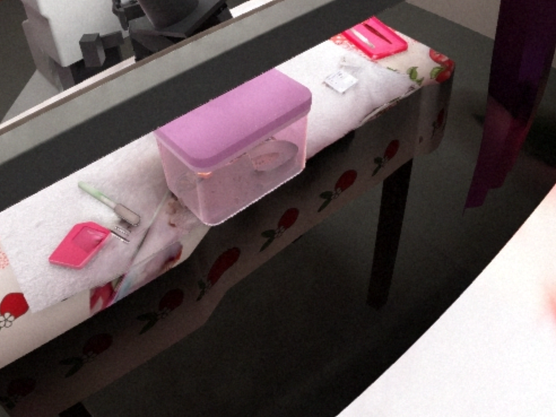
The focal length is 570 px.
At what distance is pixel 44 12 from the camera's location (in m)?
0.950

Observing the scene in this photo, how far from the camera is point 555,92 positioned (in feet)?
6.563

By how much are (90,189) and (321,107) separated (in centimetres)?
35.2

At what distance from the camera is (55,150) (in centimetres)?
34.3

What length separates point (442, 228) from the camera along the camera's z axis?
160.1 cm

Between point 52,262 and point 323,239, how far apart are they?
3.395ft

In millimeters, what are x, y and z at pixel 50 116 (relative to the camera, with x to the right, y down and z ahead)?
(-150, -59, 350)

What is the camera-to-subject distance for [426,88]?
2.829ft

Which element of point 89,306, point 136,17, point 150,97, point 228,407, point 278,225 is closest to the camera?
point 150,97

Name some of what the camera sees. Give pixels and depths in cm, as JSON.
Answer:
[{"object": "pink phone case", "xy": [382, 46], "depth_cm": 93.4}, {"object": "translucent pink plastic box", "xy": [285, 159], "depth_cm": 69.3}, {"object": "pink plastic case", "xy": [79, 241], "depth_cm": 66.7}]

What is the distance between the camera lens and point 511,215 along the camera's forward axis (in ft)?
5.301

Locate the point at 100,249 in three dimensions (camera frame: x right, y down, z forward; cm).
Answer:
(-21.2, 5.2, 66.0)

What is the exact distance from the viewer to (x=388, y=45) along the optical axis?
3.069ft

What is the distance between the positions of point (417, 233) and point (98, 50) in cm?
111.5

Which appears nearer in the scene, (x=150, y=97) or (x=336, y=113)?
(x=150, y=97)

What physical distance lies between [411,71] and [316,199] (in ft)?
0.864

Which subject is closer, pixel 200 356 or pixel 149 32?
pixel 149 32

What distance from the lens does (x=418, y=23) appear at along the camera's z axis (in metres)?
2.375
